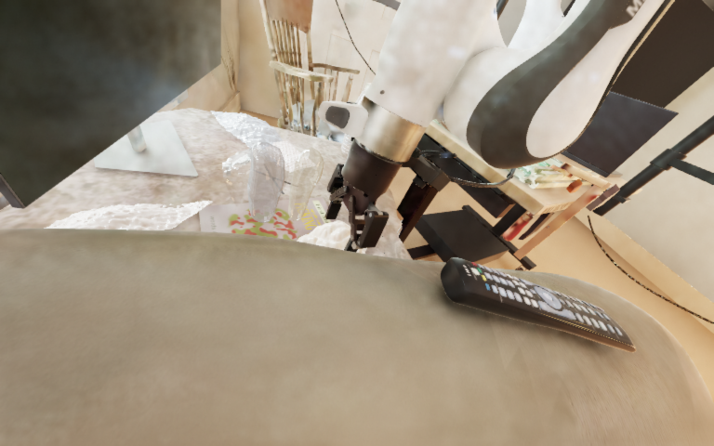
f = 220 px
Which is the far one, the wooden chair at (296, 8) or the black remote at (518, 292)? Return JSON.
Answer: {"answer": "wooden chair"}
Which is closest to the camera between the spot at (69, 195) and the spot at (535, 203)? Return JSON.
Answer: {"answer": "spot at (69, 195)"}
is the spot at (659, 350) more distant from the lens than the spot at (508, 387)
Return JSON.
Answer: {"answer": true}
Give the depth of the spot at (136, 42) relative to the camera. Use millimeters. Return JSON.
Answer: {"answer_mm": 281}
From where this photo was taken, how far away is the spot at (467, 312) in millimeters? Return JSON.
Answer: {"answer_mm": 200}
Could you check if the spot at (347, 419) is closer to the camera than 79 mm? Return JSON.
Answer: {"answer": false}
